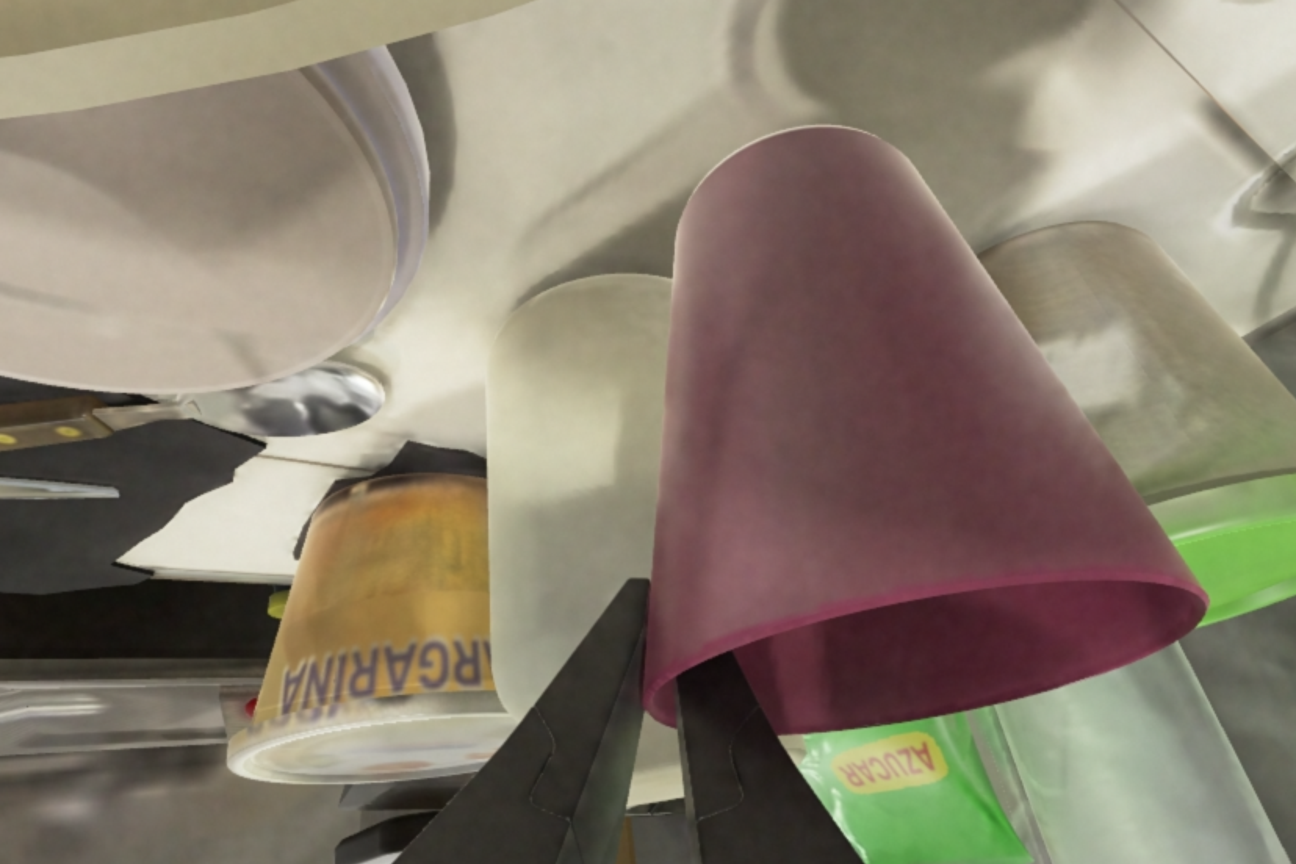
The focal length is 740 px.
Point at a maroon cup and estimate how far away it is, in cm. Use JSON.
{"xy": [918, 410], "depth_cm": 10.0}
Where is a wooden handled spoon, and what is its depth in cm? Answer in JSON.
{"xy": [331, 399], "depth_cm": 27.0}
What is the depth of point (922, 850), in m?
0.326
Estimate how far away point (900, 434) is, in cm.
9.8
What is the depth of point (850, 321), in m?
0.112
